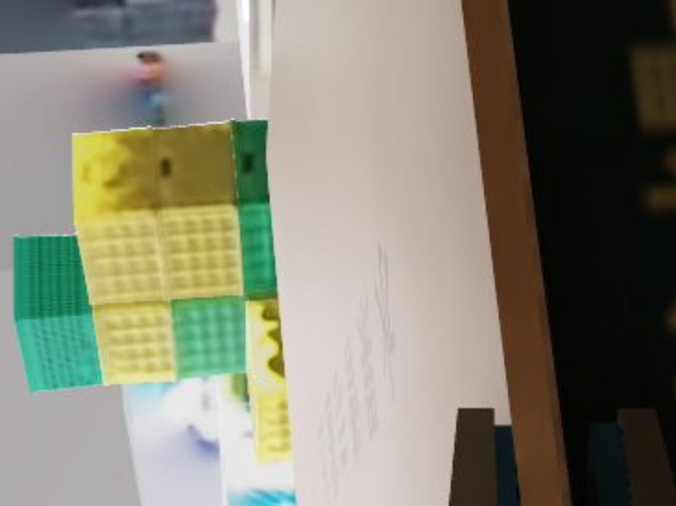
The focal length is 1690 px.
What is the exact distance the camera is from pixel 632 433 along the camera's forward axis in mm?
160

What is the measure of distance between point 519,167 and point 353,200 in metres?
0.188

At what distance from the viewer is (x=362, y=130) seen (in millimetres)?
289

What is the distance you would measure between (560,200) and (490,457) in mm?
69

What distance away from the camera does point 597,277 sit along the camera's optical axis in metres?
0.218

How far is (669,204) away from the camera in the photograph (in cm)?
22.1

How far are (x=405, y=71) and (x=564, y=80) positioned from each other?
2.2 cm

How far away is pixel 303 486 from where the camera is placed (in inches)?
22.90

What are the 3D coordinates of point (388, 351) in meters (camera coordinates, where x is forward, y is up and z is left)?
(0.275, -0.016, -0.008)

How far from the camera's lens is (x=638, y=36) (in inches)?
8.89

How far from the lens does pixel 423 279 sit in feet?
0.740

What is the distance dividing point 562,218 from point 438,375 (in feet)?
0.085

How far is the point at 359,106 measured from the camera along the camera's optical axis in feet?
0.959

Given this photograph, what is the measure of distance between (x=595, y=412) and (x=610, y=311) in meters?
0.013

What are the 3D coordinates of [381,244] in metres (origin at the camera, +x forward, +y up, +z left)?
(0.274, 0.001, -0.007)

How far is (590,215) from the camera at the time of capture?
0.219 meters

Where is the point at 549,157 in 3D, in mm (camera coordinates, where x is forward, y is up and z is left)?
(221, 13, -28)

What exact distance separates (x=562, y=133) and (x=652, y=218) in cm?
1.6
